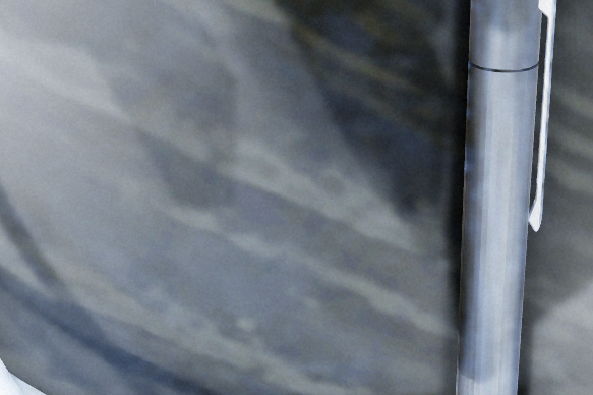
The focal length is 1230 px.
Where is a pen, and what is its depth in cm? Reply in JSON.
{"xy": [497, 254], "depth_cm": 16.2}
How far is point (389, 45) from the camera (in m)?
0.159
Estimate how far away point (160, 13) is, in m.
0.157
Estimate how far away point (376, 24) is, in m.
0.157
